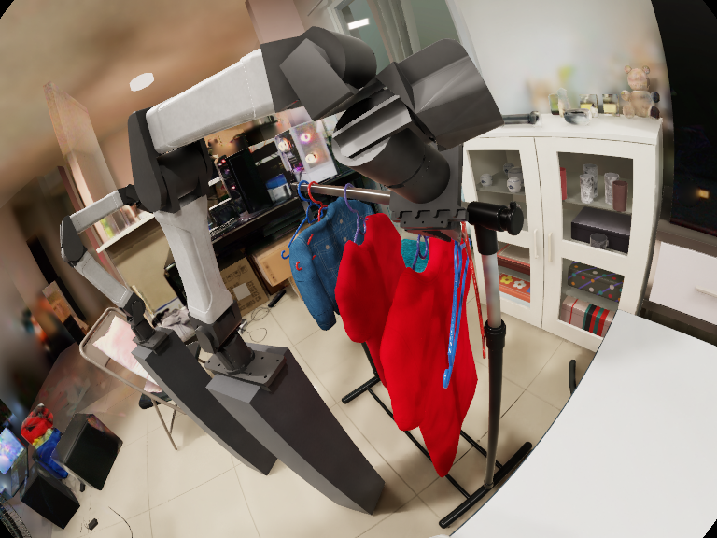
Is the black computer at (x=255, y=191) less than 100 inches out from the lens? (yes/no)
yes

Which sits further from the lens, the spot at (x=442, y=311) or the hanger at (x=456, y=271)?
the spot at (x=442, y=311)

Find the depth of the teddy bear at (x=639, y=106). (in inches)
~25.6 inches

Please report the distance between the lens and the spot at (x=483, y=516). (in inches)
~8.3 inches

